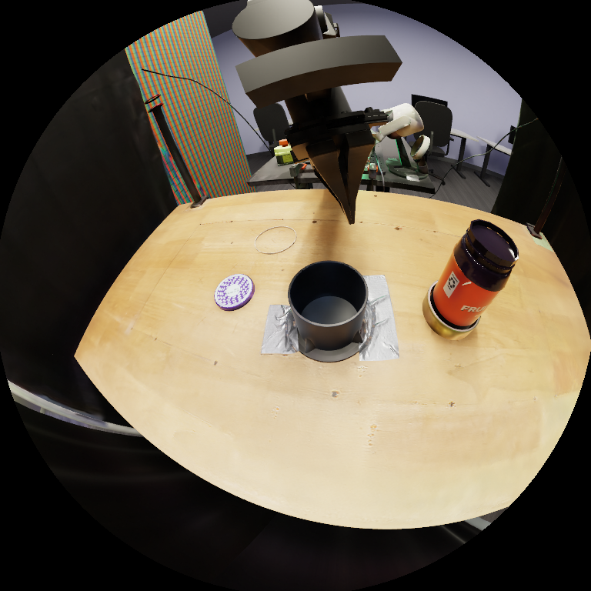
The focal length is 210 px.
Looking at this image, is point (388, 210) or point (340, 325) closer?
point (340, 325)

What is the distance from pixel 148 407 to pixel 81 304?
39.3cm

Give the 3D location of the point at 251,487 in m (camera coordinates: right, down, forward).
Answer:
(-0.047, 0.204, 0.149)

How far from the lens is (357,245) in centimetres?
32.6

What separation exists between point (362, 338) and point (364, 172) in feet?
1.76

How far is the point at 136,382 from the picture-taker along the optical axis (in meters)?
0.24

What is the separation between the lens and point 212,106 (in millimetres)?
845

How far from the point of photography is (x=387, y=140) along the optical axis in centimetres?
79.2

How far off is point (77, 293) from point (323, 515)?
661mm

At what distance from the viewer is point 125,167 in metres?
0.39

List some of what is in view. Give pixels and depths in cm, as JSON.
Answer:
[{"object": "tape roll", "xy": [453, 335], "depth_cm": 19.4}, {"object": "jar", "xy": [482, 279], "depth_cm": 13.2}, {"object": "dark grey holder", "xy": [327, 332], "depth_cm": 18.8}]

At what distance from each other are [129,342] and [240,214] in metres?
0.37

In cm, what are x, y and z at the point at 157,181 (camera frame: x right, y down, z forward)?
(-49.9, -41.0, 55.3)

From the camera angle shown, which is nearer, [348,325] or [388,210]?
[348,325]

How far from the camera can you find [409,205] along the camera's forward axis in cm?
37.8

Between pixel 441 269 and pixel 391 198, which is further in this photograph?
pixel 391 198

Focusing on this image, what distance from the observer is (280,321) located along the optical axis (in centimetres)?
26.7

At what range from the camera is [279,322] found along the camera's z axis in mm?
266
